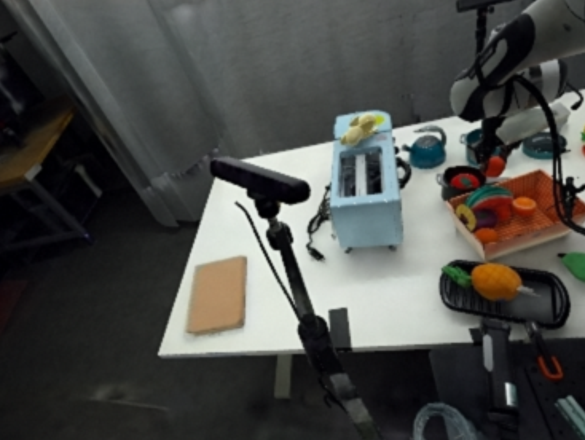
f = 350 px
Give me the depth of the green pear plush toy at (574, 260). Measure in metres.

0.86 m from the camera.

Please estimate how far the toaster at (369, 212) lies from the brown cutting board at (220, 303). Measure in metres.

Looks like 0.52 m.

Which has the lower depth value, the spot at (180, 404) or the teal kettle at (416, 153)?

I'd say the teal kettle at (416, 153).

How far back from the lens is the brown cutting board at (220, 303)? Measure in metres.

It's roughly 1.07 m from the lens.

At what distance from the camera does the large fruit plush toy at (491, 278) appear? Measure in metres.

About 0.83 m.

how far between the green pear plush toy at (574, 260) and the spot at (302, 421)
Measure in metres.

Estimated: 1.18 m.

